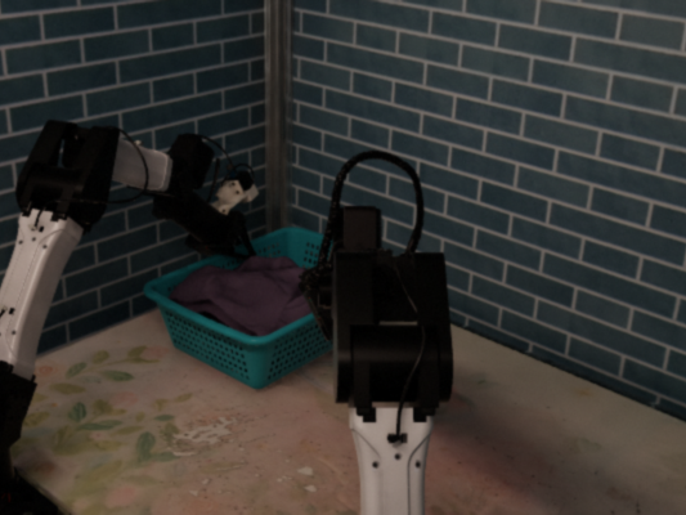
Prompt: The turquoise plastic basket at x=157, y=292 is how far from the camera? Give it in cm. No need to be exact. Say it as you would aloud.
Response: one hundred thirty-seven centimetres

Prompt: The spot at x=264, y=263 is how far from the camera? Give it in cm. No need to be exact. Say it as you would aloud.
Response: one hundred forty-seven centimetres

Prompt: The spot at x=403, y=117 is how far from the camera? Give it in cm. No need to be exact. Say it as you would aloud.
Response: one hundred fifty-two centimetres

Prompt: The spot at x=476, y=510 is how far from the camera? Give it in cm. No need to be exact. Say it as you would aloud.
Response: one hundred eleven centimetres

Prompt: The spot at x=561, y=339 is how far from the camera? Give it in cm. No need to be exact. Say it as you would aloud.
Response: one hundred forty-four centimetres

Prompt: The spot at x=480, y=179 is how far from the camera? Give it in cm. No need to be exact. Say it as you would aloud.
Response: one hundred forty-five centimetres

Prompt: what depth is the spot at x=648, y=464 at
Give it in cm. No need to be exact. Say it as you would aloud.
Response: one hundred twenty-one centimetres

Prompt: the spot at x=237, y=385 further than 56 centimetres from cam
Yes or no?
Response: yes

